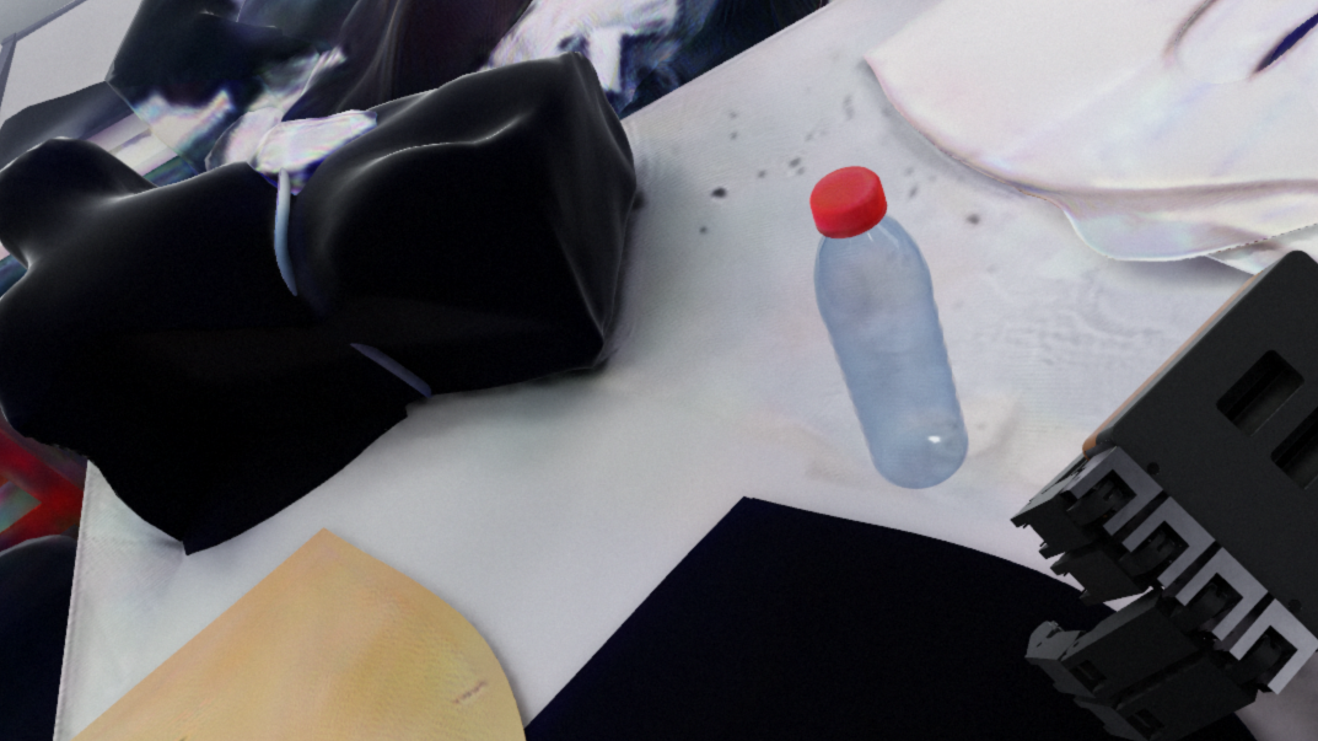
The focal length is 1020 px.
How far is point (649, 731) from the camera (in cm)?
63.5
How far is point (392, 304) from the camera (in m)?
0.79
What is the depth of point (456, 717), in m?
0.69
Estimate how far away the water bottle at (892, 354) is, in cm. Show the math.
Real size ≈ 6.5 cm
Endpoints: (840, 372), (945, 337)
Size in pixels = √((945 − 840)² + (372 − 337)²) = 111 px
Distance from the camera = focal length × real size / size in pixels = 1020 × 6.5 / 111 = 59.7 cm
